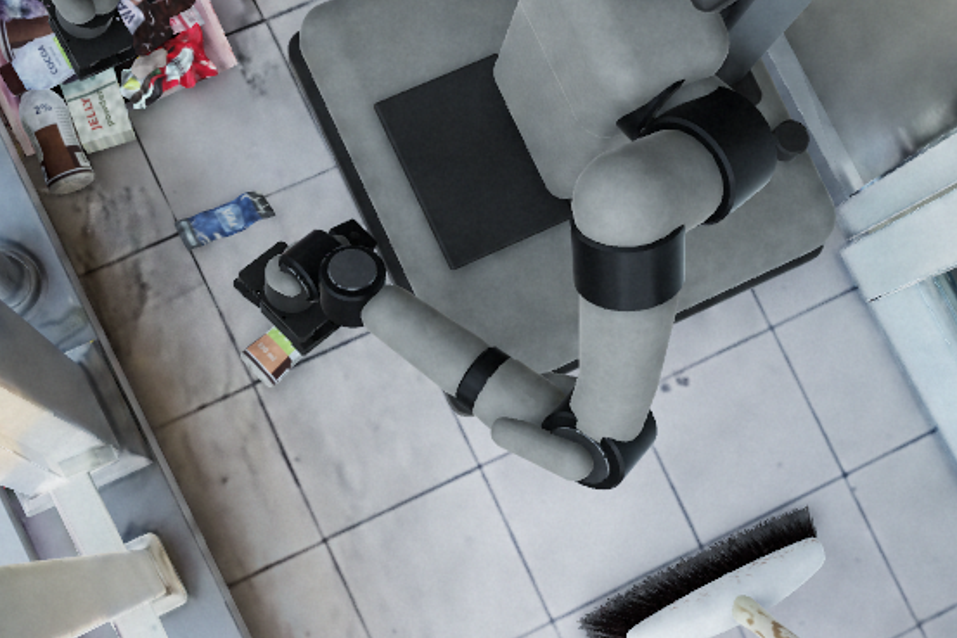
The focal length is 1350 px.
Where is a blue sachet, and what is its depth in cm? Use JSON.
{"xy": [191, 227], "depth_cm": 160.2}
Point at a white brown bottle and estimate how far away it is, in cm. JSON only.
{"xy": [61, 156], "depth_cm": 154.5}
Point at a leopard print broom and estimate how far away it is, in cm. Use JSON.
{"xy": [765, 580], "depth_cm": 149.9}
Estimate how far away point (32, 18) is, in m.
1.56
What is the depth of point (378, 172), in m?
1.45
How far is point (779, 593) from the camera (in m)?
1.50
